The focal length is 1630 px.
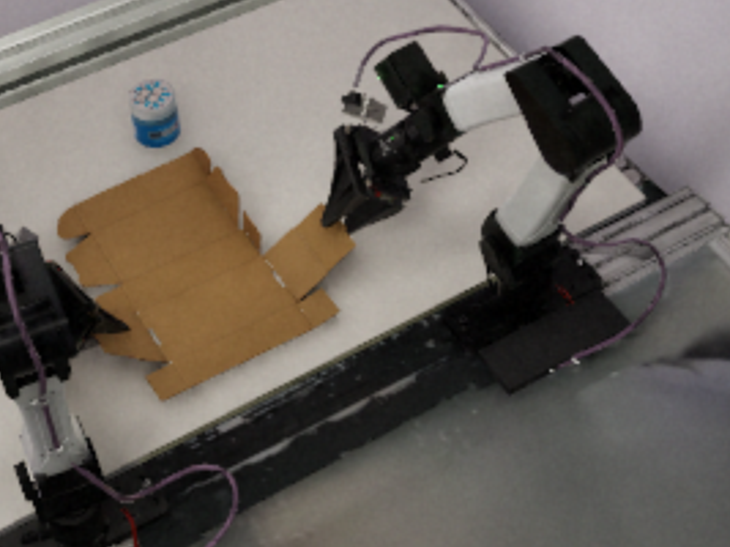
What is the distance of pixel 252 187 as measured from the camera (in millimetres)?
2160

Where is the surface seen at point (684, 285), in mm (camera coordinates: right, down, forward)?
(396, 16, 2050)

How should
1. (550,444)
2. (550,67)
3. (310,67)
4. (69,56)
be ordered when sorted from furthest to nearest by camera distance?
(310,67)
(550,444)
(550,67)
(69,56)

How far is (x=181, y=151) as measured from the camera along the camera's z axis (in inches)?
86.67

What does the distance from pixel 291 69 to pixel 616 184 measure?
19.11 inches

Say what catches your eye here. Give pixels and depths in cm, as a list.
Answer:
- brown cardboard box [157,244]: 208.8 cm

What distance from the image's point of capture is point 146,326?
2.013 metres

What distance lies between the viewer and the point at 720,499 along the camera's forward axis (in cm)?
186.8

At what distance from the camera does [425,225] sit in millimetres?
2115

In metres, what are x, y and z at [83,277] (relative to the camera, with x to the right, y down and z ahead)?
(-0.357, 0.005, 2.051)

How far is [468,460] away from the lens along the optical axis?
1.893m

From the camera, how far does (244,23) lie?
2358 millimetres

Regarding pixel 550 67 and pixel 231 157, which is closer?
pixel 550 67

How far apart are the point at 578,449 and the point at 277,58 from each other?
2.460 ft

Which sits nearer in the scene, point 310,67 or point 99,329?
point 99,329

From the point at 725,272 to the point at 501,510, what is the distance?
450mm

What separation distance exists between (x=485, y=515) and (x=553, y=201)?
0.364m

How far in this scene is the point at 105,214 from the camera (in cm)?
211.0
